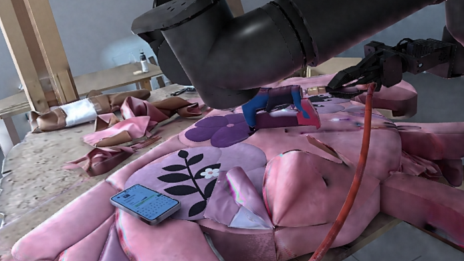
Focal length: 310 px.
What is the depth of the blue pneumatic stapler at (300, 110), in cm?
84.3
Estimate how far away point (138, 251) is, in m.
0.524
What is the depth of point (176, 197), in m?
0.658
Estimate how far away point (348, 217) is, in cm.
57.2
